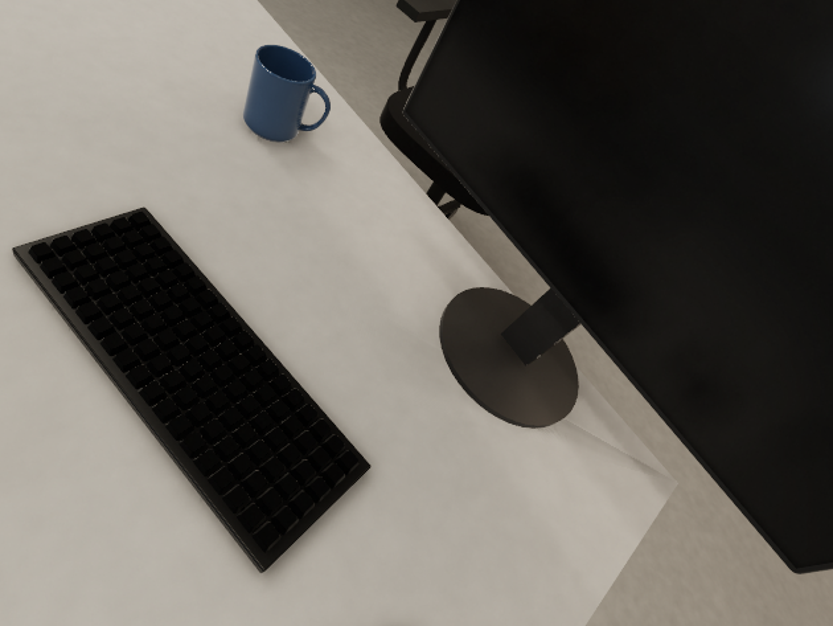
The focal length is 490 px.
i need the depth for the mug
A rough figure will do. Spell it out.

Sixty-four centimetres

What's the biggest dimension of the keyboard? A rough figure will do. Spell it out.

Thirty-five centimetres

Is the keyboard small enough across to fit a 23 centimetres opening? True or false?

True

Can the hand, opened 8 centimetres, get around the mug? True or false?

False

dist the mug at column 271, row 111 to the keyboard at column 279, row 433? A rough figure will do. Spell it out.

Forty-three centimetres

